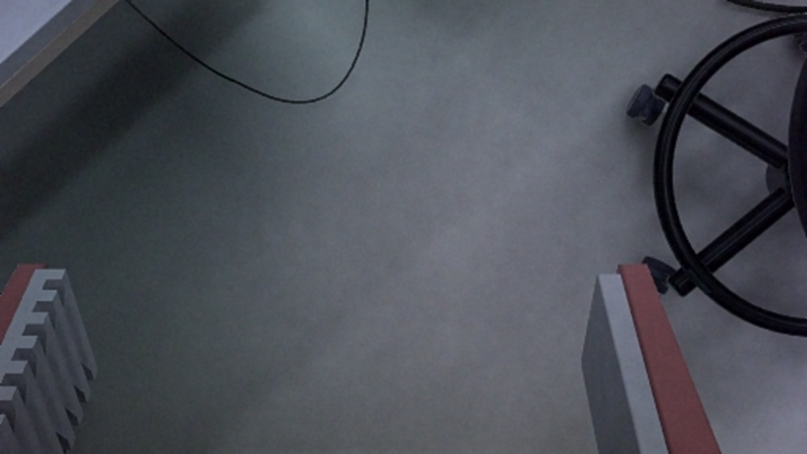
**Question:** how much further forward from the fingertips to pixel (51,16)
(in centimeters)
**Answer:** 27.7

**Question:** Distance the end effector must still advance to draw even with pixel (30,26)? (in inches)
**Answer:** 10.8

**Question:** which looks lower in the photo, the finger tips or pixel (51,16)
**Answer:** the finger tips

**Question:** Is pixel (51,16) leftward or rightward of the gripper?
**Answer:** left

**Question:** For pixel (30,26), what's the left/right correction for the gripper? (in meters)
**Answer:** left by 0.154

